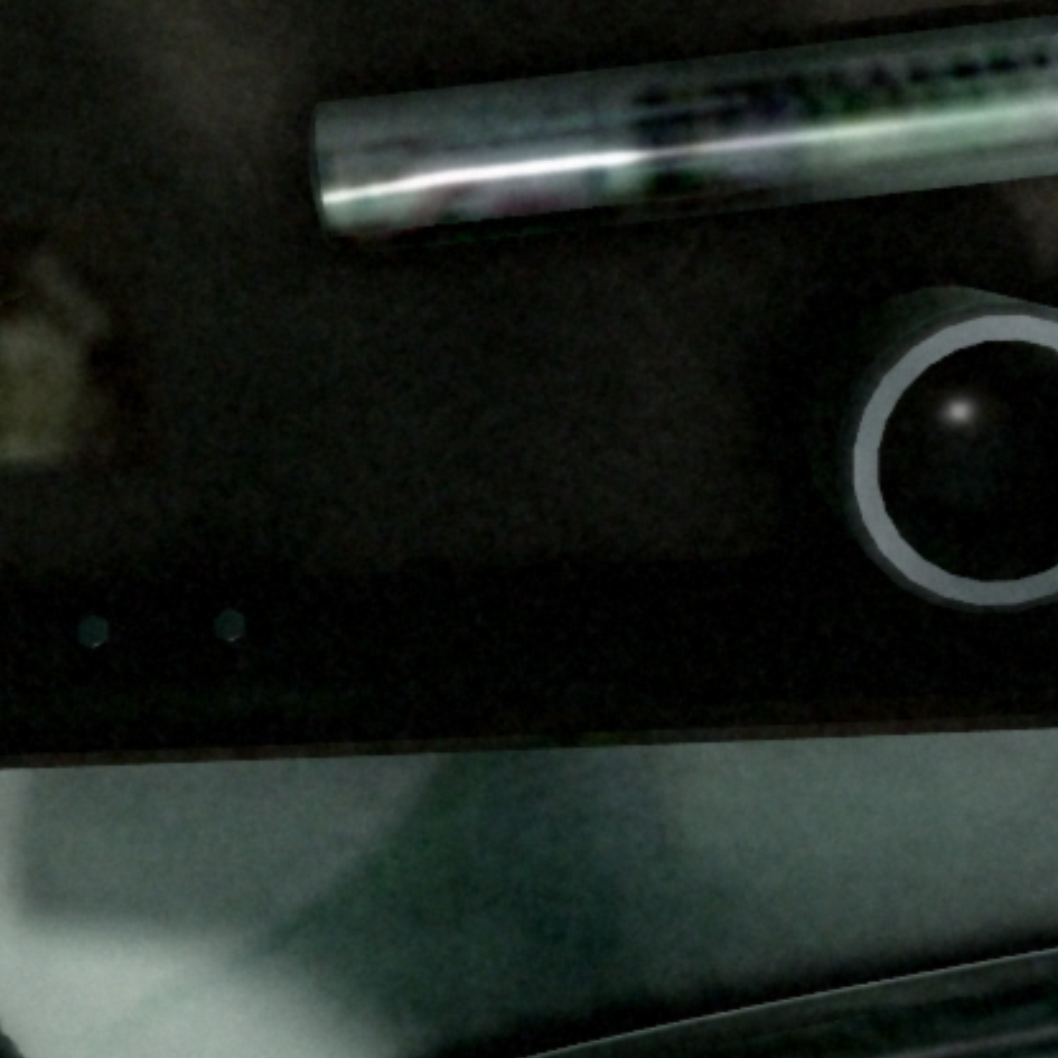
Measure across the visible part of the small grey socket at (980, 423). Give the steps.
Real span ≈ 2.4 cm
Edges: (935, 604), (1012, 297)
Apparent span = √((1012 - 935)² + (604 - 297)²) = 317 px
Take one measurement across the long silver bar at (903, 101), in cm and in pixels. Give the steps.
Real span ≈ 1.3 cm
Edges: (896, 33), (914, 190)
Apparent span = √((914 - 896)² + (190 - 33)²) = 158 px
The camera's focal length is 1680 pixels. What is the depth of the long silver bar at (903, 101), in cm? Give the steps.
Depth = focal length · real span / apparent span = 1680 · 1.3 / 158 = 13.8 cm
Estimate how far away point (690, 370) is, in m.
0.162
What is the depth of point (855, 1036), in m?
0.167
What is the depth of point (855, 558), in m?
0.164
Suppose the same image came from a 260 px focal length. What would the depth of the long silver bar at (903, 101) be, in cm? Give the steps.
Depth = focal length · real span / apparent span = 260 · 1.3 / 158 = 2.1 cm
